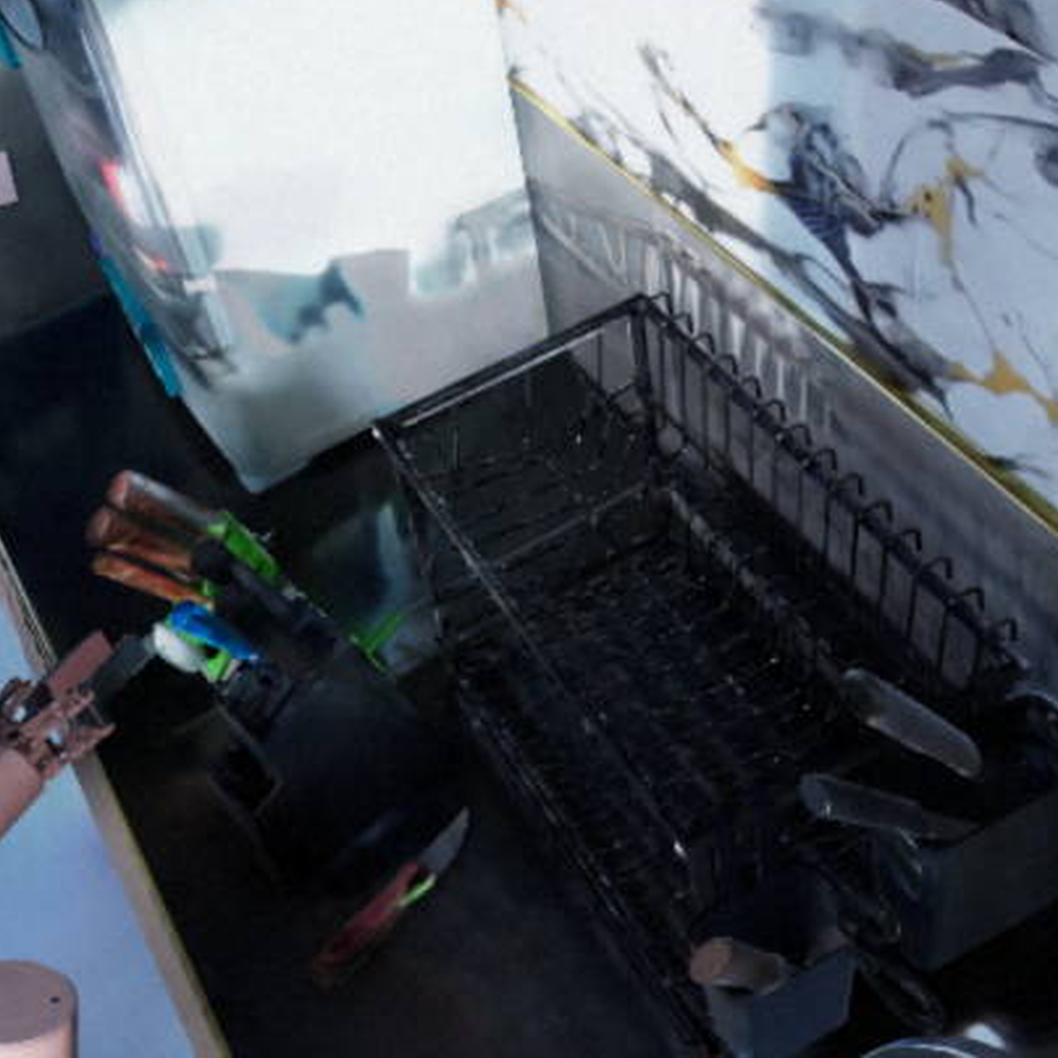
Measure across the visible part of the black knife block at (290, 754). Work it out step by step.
Actual size ~ 16.1 cm
Opposite edges: (226, 814), (380, 672)
Size in pixels = sqrt((380 - 226)**2 + (814 - 672)**2) = 209 px
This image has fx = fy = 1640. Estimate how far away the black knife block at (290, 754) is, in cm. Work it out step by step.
Depth = focal length * actual size / size in pixels = 1640 * 16.1 / 209 = 126.3 cm
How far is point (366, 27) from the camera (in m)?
1.29
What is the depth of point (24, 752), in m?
1.07
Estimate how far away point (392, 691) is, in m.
1.19
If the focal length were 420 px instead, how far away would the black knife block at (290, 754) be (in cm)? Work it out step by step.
Depth = focal length * actual size / size in pixels = 420 * 16.1 / 209 = 32.4 cm
